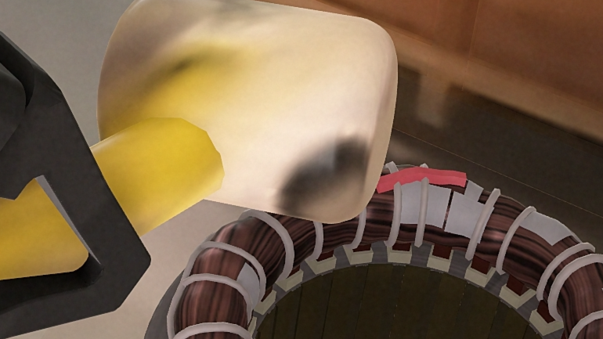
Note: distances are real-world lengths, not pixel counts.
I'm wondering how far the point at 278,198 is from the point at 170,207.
roughly 1.0 inches
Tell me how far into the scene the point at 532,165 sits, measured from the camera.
roughly 69.1 inches
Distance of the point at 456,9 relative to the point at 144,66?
roughly 59.5 inches
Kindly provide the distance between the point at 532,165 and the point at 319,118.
roughly 60.4 inches
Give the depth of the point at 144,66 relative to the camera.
roughly 10.5 inches
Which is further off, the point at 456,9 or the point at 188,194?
the point at 456,9
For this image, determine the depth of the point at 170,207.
roughly 10.3 inches
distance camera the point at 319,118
roughly 10.1 inches
